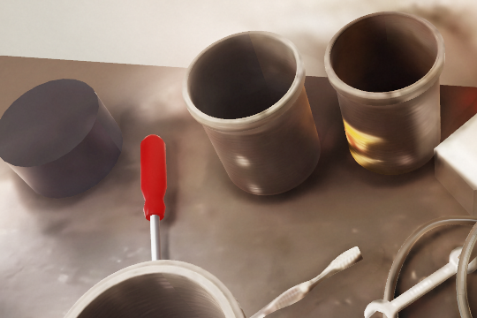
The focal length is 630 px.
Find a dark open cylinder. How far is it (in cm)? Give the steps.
Location: (391, 53)
Edge pixels: (384, 11), (384, 174)
Span in the image = 174 − 11 = 163 px
Real span ≈ 14.9 cm
Distance from the camera = focal length × real span ÷ span in the image = 630 × 14.9 ÷ 163 = 57.6 cm
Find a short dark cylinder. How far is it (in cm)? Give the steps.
Location: (51, 119)
Edge pixels: (20, 96), (102, 179)
Span in the image = √((102 − 20)² + (179 − 96)²) = 117 px
Real span ≈ 12.9 cm
Distance from the camera = focal length × real span ÷ span in the image = 630 × 12.9 ÷ 117 = 69.5 cm
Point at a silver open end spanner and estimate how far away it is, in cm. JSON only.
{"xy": [389, 311], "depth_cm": 50.9}
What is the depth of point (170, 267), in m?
0.38
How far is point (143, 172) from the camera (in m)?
0.63
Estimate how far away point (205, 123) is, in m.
0.53
